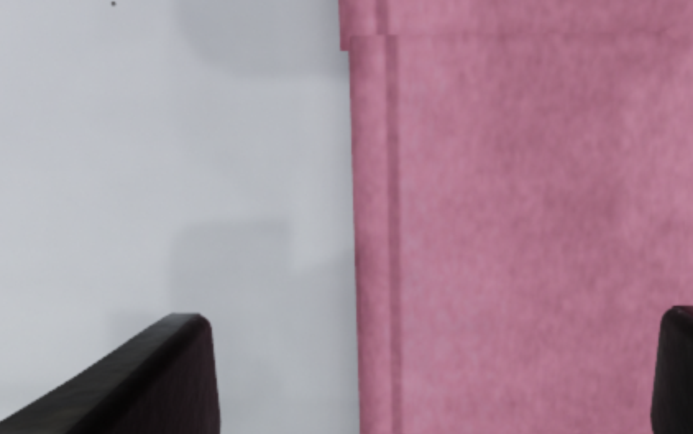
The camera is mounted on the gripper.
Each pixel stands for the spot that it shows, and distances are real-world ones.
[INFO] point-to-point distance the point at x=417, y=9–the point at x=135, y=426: 8 centimetres
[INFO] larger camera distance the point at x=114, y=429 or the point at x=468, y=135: The point at x=468, y=135
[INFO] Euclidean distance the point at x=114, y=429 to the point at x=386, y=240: 7 centimetres
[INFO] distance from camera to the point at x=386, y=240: 14 centimetres
